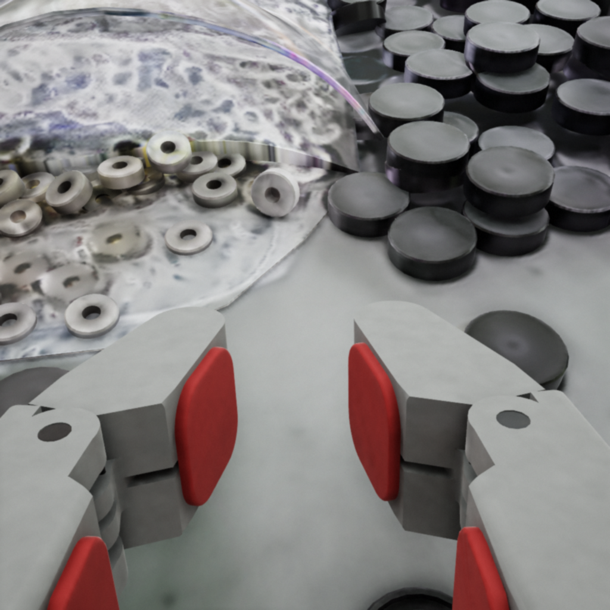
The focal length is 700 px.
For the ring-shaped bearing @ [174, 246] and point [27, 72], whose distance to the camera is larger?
point [27, 72]
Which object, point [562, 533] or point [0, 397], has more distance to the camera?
point [0, 397]
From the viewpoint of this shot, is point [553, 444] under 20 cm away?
yes
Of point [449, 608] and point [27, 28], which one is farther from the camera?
point [27, 28]
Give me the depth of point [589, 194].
27.8 cm
